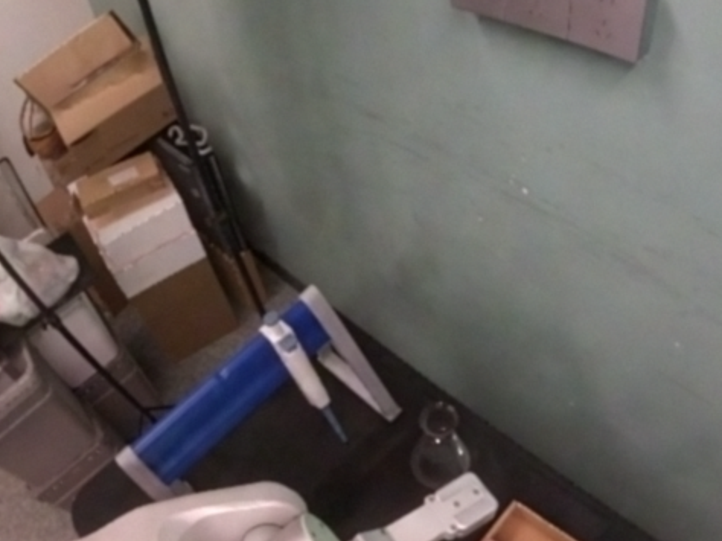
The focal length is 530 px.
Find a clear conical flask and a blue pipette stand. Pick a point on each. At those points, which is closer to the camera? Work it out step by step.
Clear conical flask: at (448, 460), depth: about 66.9 cm
Blue pipette stand: at (245, 375), depth: about 55.6 cm
Compare the depths: 55.6 < 66.9
Answer: blue pipette stand
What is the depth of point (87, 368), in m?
1.276
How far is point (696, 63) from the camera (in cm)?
49.1
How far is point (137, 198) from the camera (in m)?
1.428
